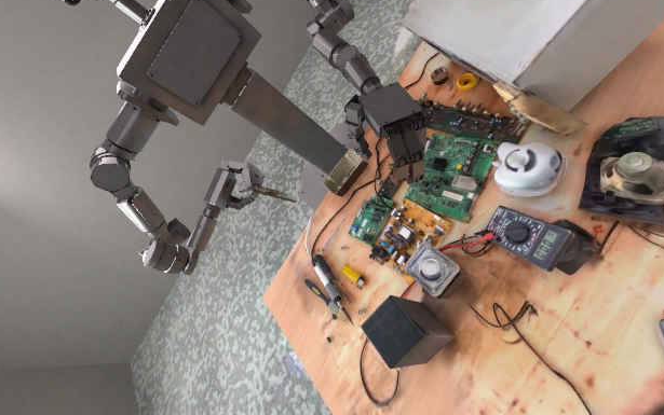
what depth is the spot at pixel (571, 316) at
About 465 millimetres from the camera.
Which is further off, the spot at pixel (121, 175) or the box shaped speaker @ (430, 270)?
That would be the spot at pixel (121, 175).
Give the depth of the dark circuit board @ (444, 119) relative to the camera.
706 millimetres, roughly.
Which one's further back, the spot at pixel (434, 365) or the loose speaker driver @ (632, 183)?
The spot at pixel (434, 365) is deeper.
